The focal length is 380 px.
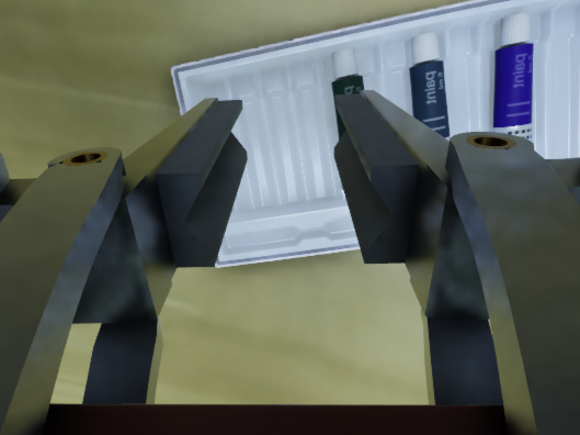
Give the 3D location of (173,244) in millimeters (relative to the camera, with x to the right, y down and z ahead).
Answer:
(-22, 5, 70)

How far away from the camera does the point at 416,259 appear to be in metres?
0.065

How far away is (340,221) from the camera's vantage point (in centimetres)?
18.1

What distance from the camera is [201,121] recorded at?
0.094 m

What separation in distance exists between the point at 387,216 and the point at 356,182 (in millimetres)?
23

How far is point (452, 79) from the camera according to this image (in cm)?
17.2

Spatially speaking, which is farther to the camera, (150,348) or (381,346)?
(381,346)

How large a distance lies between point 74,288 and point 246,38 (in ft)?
0.553

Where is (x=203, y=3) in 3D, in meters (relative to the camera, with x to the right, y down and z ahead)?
(-0.039, -0.097, 0.172)

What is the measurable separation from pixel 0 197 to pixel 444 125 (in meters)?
0.161

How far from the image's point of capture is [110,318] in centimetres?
6.1

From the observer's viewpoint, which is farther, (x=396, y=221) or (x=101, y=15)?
(x=101, y=15)

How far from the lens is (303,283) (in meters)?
0.202

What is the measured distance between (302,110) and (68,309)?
0.162 m

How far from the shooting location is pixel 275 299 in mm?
205

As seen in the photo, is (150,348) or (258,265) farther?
(258,265)

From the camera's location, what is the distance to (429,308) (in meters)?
0.060

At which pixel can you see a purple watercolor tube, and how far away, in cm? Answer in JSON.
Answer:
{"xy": [519, 74], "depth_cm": 15.9}
